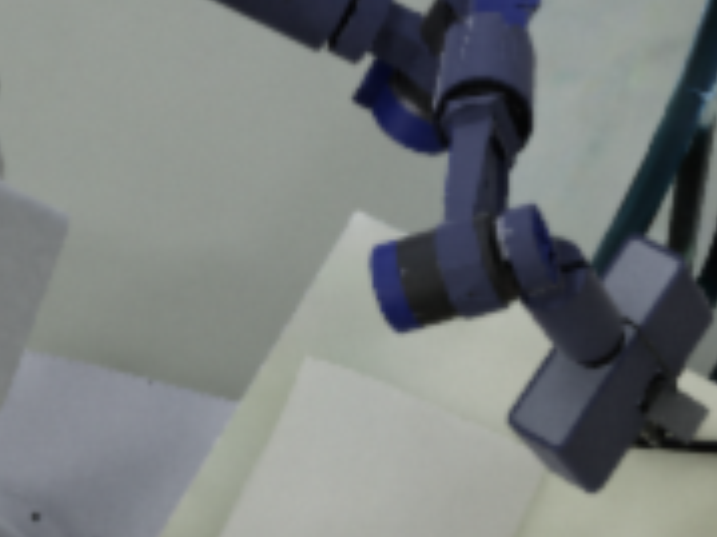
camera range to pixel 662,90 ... 2.6 meters
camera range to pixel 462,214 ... 1.2 meters
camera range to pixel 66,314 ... 2.5 meters
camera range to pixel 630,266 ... 1.3 meters
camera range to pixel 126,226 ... 2.6 meters
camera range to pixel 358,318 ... 1.7 meters
